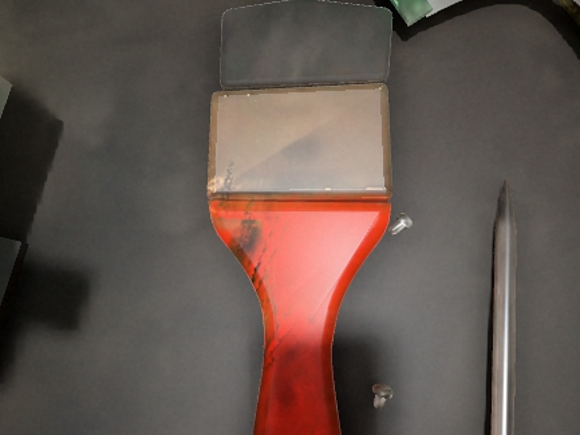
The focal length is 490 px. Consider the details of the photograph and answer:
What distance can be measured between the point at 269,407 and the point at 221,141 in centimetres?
6.7

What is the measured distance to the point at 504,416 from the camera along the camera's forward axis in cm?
11.4

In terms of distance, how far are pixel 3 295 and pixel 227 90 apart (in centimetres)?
8.3

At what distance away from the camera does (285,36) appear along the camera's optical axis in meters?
0.137

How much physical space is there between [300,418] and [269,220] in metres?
0.048

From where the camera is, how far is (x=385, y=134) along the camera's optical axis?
12.4 centimetres

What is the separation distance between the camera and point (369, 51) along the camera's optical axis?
0.133 metres

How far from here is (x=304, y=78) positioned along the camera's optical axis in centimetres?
13.1

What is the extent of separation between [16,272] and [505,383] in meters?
0.133

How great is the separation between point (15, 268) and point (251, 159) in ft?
0.240

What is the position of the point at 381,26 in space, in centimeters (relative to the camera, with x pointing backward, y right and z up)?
(-13.6, 2.5, 5.2)

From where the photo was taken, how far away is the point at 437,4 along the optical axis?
0.137m

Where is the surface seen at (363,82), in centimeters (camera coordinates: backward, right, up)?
(-13.1, 2.0, 3.6)

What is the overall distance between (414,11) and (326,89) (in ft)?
0.115

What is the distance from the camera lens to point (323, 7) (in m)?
0.140

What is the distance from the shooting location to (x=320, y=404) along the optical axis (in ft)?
0.368

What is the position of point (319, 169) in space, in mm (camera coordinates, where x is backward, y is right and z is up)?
(-123, 7, 12)

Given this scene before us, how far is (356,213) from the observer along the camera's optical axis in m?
0.118
